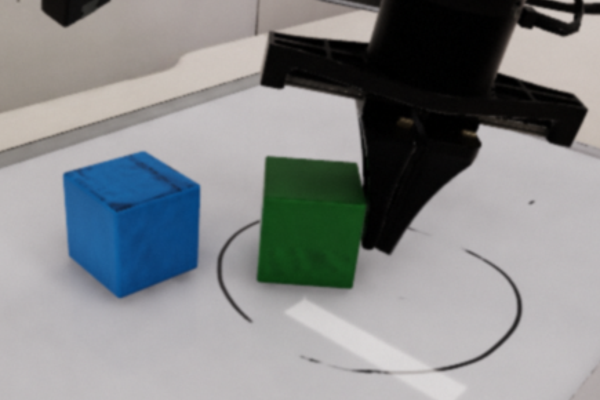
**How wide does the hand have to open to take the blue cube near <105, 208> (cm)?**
7 cm

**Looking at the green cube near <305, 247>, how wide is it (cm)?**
5 cm

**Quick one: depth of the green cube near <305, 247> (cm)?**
36 cm

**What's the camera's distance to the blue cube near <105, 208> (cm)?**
34 cm

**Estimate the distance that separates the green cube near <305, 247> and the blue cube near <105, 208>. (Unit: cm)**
10 cm

